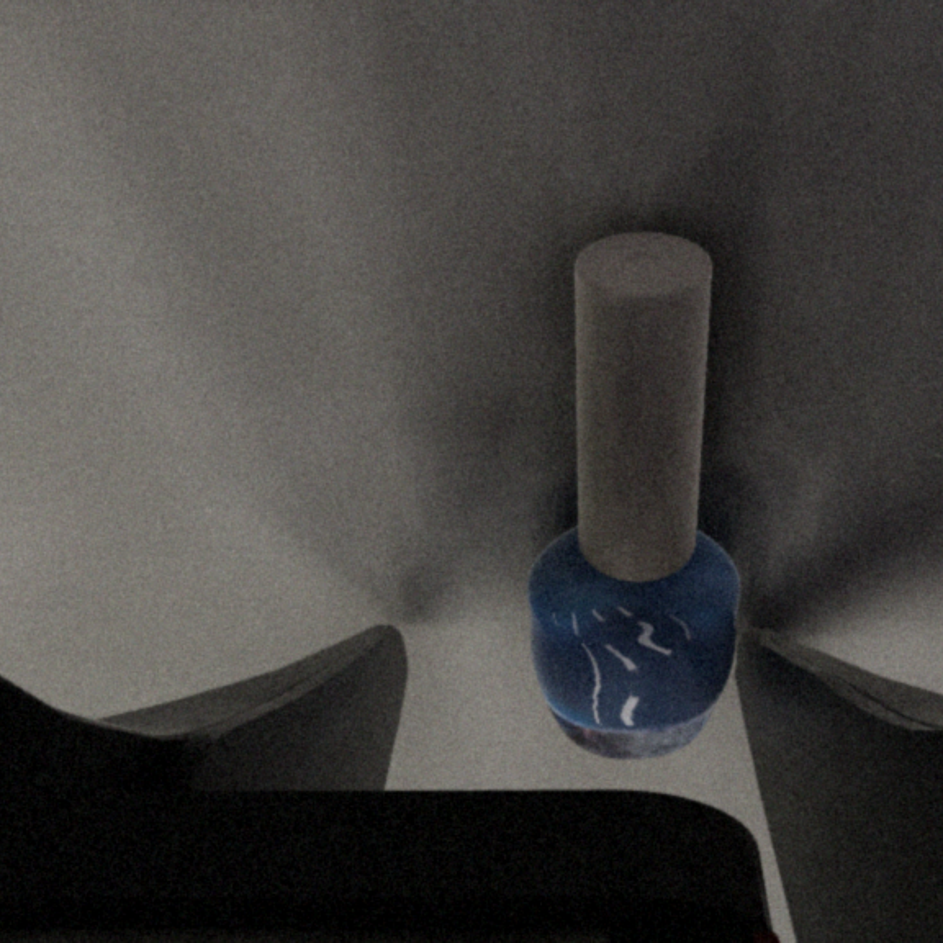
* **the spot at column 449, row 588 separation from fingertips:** 23 mm
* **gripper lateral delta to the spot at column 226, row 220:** left 42 mm
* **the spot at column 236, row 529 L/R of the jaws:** left
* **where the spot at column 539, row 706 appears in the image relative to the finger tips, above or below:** below
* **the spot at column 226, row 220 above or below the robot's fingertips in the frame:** above
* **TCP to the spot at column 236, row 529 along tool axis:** 8 mm
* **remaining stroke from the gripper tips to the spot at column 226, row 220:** 6 mm
